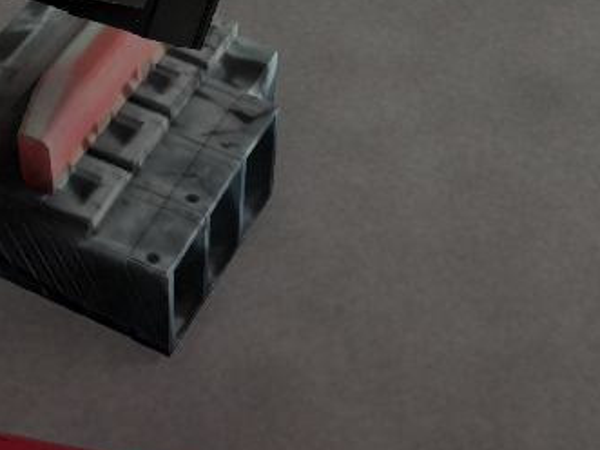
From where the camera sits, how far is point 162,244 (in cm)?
33.9

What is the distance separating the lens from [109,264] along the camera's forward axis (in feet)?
1.13

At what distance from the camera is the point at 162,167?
357 millimetres

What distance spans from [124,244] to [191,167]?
3.5cm

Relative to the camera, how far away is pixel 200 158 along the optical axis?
1.181 feet

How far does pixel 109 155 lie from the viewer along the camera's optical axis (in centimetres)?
35.0

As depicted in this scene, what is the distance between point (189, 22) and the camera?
27.1cm

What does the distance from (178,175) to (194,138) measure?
1.6cm

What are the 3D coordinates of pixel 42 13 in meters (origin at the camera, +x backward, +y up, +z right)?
(-0.395, 0.074, -0.090)

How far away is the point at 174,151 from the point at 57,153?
4.5 centimetres

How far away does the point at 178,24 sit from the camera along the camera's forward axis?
0.871 feet

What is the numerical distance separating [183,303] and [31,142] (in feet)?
0.28

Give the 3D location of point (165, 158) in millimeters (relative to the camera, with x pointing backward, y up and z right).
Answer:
(-359, 21, -42)

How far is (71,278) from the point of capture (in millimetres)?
361
